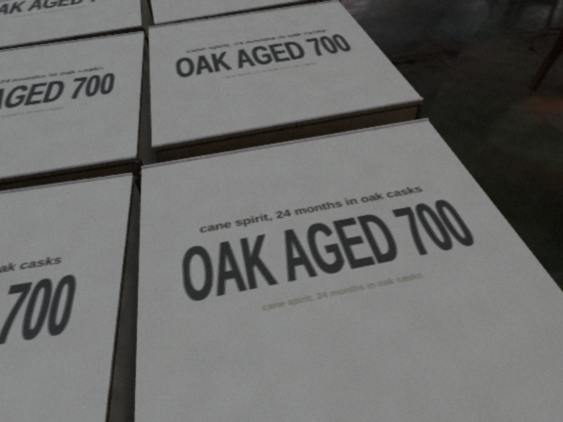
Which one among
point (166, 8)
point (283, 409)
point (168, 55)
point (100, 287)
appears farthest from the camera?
point (166, 8)

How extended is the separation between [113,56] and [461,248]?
0.550ft

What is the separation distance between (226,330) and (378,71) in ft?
0.404

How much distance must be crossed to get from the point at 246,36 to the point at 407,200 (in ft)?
0.397

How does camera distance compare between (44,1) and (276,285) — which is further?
(44,1)

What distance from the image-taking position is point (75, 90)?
0.544ft

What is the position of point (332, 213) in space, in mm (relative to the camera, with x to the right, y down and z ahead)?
(15, 1, 116)

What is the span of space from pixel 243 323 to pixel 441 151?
85mm

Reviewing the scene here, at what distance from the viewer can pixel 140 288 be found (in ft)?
0.334

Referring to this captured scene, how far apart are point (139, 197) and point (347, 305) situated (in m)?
0.078

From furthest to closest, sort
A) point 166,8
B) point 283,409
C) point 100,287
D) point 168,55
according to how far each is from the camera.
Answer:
1. point 166,8
2. point 168,55
3. point 100,287
4. point 283,409

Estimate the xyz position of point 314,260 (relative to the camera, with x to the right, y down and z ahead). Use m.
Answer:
(0.009, 0.013, 0.106)

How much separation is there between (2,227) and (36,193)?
0.014 m

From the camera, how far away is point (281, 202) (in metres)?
0.120

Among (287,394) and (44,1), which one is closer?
(287,394)

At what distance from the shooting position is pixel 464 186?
0.122m

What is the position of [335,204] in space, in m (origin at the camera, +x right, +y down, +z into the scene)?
(0.016, -0.002, 0.119)

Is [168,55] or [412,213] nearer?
[412,213]

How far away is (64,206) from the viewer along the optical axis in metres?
0.122

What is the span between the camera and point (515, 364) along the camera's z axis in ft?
0.283

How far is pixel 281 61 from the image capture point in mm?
175

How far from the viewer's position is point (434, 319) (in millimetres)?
94

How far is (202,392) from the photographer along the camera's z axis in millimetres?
84
